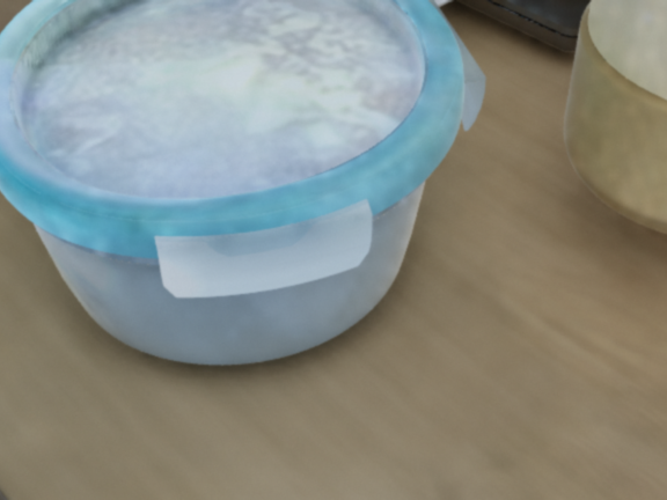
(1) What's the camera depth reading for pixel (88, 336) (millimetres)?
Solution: 347
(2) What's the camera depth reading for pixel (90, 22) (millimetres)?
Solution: 360
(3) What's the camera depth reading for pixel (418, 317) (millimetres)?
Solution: 350
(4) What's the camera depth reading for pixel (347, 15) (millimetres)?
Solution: 354
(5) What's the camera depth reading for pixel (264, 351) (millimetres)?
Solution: 323
